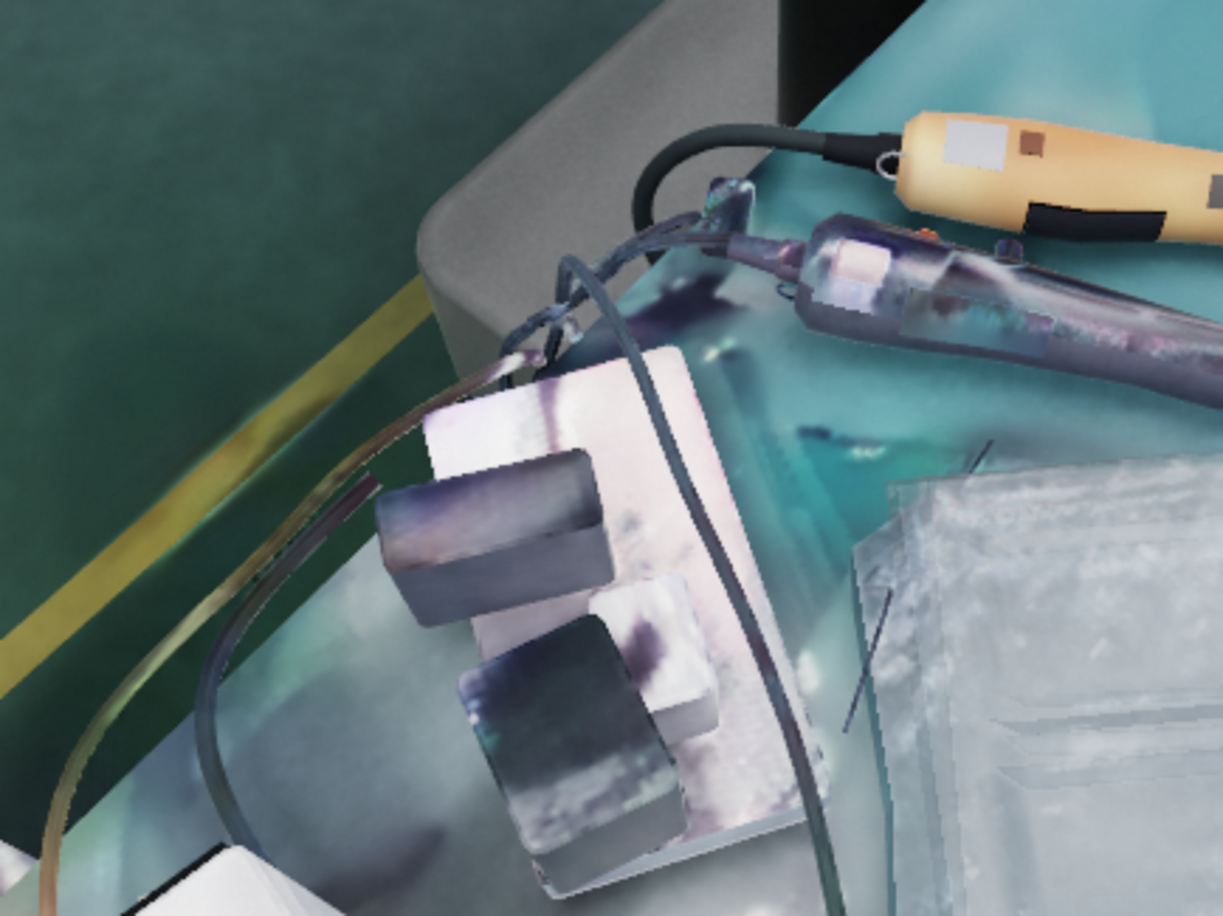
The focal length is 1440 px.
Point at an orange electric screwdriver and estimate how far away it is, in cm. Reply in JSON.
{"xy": [996, 181], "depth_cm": 54.4}
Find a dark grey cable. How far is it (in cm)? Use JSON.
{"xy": [725, 139], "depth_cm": 57.6}
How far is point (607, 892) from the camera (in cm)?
46.1
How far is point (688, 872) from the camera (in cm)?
46.3
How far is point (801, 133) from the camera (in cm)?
56.4
